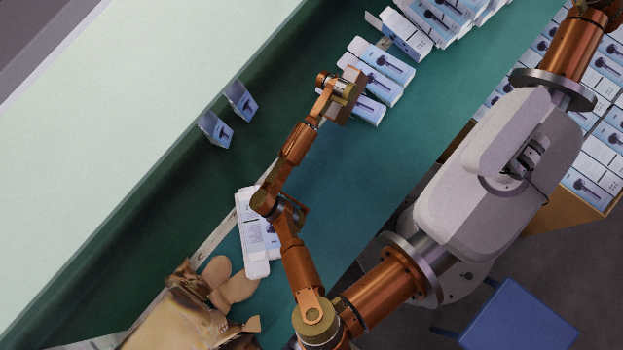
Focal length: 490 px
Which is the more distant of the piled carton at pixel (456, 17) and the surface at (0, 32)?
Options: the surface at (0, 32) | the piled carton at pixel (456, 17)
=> the piled carton at pixel (456, 17)
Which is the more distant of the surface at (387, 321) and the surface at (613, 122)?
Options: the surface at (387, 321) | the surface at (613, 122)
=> the surface at (387, 321)
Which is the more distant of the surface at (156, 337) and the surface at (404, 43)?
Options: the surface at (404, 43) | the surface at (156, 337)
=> the surface at (404, 43)
